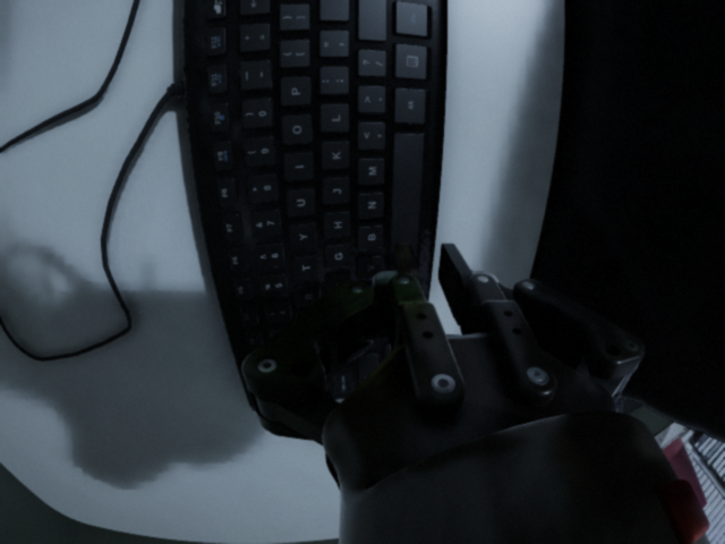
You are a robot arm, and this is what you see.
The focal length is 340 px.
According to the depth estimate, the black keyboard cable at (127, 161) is 14.1cm from the camera.
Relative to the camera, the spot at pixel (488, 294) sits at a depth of 11.8cm.
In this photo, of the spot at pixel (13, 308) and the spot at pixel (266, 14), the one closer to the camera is the spot at pixel (266, 14).
